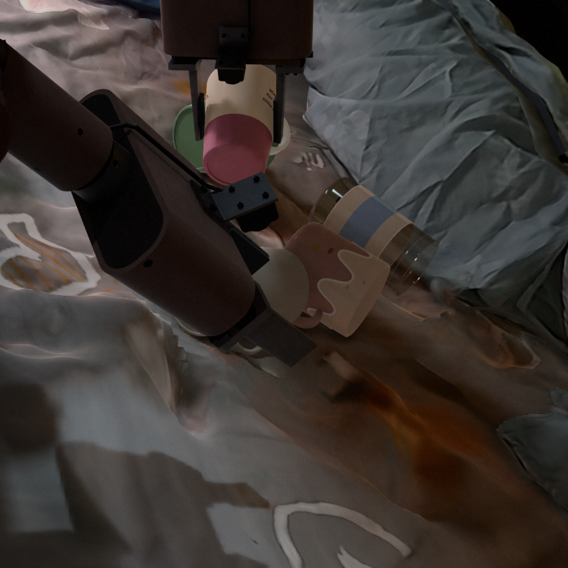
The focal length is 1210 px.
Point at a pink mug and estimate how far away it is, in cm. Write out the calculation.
Location: (326, 263)
Endpoints: (300, 327), (349, 240)
Apparent size = √((349 - 300)² + (327 - 240)²) = 100 px
True size ≈ 9.7 cm
Depth = focal length × true size / apparent size = 1210 × 9.7 / 100 = 117.4 cm
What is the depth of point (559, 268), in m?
1.366
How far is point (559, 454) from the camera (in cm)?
111.8
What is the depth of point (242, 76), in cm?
113.0
